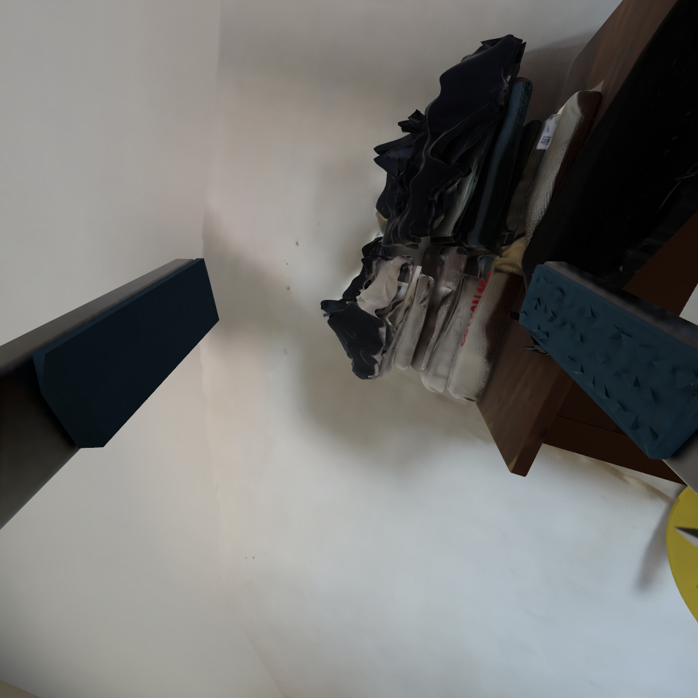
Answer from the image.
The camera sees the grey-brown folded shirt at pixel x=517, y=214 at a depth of forty-six centimetres.
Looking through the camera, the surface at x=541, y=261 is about thirty-nine centimetres away.
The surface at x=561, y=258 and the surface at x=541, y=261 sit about five centimetres from each other.
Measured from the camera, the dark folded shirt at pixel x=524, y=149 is forty-five centimetres away.
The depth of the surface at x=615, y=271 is twenty-six centimetres.
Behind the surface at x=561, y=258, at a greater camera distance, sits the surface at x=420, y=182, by fourteen centimetres.
